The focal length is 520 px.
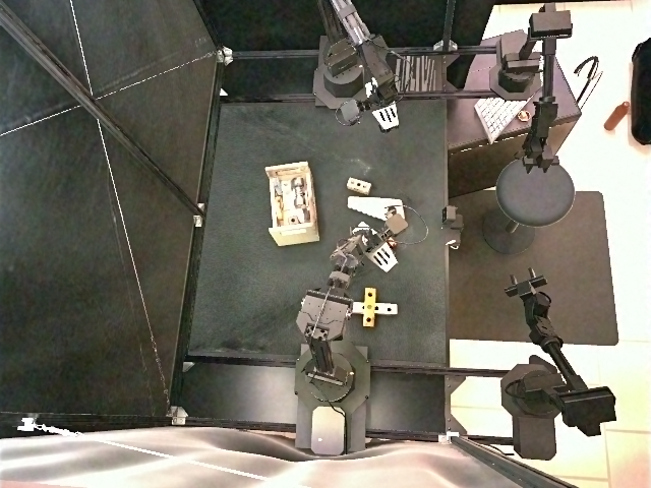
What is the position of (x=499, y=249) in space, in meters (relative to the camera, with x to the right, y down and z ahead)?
(0.754, 0.024, 2.252)

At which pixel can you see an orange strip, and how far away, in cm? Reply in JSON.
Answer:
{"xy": [369, 301], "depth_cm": 147.2}

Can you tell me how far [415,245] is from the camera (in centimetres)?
153.0

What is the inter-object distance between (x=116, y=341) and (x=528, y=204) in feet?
4.586

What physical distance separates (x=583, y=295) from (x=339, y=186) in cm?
123.2

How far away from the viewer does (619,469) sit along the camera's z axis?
1.961 metres

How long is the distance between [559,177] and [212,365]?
1341mm

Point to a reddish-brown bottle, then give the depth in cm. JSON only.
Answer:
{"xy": [609, 122], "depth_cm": 231.9}

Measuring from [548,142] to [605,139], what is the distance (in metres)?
0.527

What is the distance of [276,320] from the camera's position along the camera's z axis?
151.1cm

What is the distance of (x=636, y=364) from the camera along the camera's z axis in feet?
6.771

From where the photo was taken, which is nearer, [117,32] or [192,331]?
[117,32]

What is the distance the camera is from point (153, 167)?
1272 mm

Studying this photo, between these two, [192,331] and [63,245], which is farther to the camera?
[192,331]

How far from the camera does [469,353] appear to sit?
215.0 cm

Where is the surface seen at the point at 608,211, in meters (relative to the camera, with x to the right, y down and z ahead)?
(1.229, -0.139, 2.260)

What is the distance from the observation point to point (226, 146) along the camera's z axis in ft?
5.596

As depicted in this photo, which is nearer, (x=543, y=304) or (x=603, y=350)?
(x=543, y=304)

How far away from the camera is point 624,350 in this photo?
2085 mm

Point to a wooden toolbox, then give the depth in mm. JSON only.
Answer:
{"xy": [284, 232], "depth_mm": 1496}
